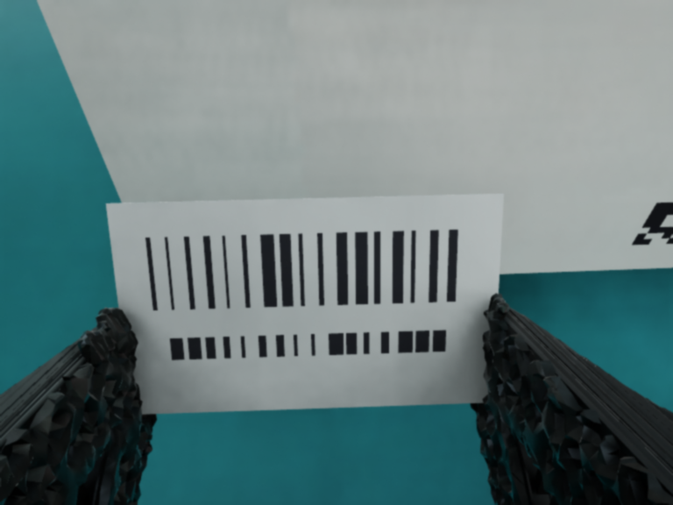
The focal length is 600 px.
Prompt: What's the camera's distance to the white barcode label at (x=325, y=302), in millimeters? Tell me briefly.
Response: The distance from the camera to the white barcode label at (x=325, y=302) is 88mm.

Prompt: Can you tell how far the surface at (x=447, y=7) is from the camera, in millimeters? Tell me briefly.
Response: In this image, the depth of the surface at (x=447, y=7) is roughly 112mm.

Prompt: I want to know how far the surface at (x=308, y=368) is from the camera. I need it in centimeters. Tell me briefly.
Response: The depth of the surface at (x=308, y=368) is 9.1cm.

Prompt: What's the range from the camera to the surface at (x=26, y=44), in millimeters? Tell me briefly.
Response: In this image, the depth of the surface at (x=26, y=44) is roughly 354mm.

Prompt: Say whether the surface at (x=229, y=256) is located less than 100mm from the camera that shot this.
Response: Yes.

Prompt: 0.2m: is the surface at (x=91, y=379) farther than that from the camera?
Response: No.

